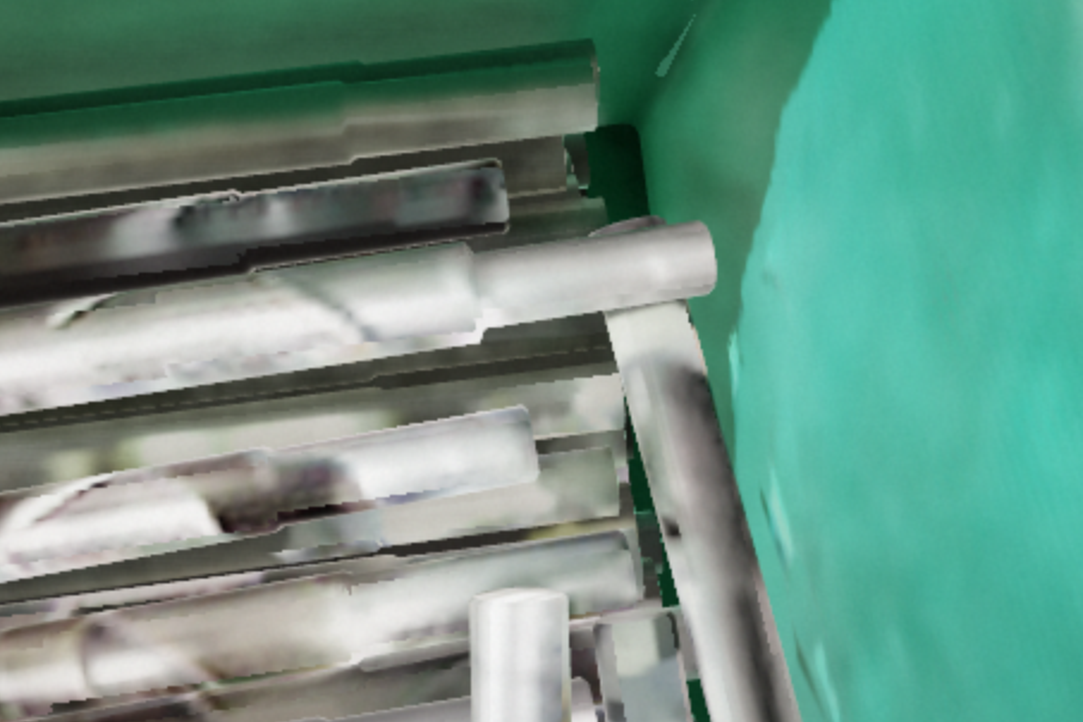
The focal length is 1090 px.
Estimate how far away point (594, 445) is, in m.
0.16
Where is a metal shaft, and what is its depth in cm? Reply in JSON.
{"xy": [65, 522], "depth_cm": 13.3}
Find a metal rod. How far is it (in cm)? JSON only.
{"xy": [756, 672], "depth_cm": 13.2}
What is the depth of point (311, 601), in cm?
12.7
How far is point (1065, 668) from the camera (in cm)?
8.3
